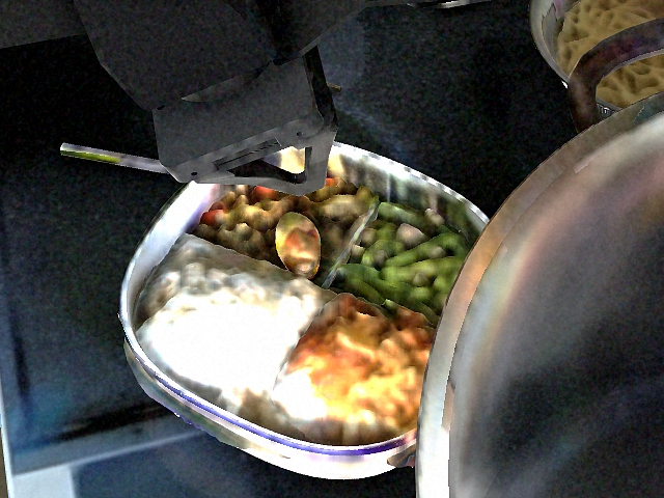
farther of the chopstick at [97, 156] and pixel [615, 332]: the chopstick at [97, 156]
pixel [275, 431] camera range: 48 cm
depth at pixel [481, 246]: 29 cm
